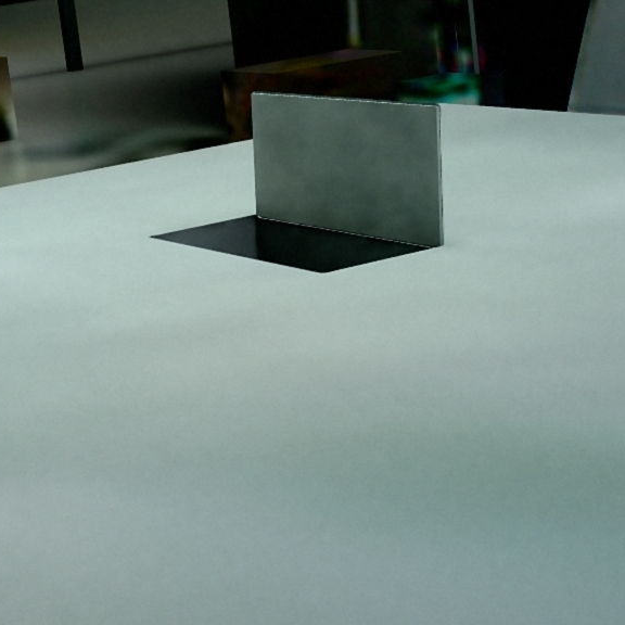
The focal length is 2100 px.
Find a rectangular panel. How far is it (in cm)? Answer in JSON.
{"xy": [384, 147], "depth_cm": 168.5}
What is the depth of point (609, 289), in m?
1.411
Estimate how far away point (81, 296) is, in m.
1.603
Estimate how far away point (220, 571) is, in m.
0.940
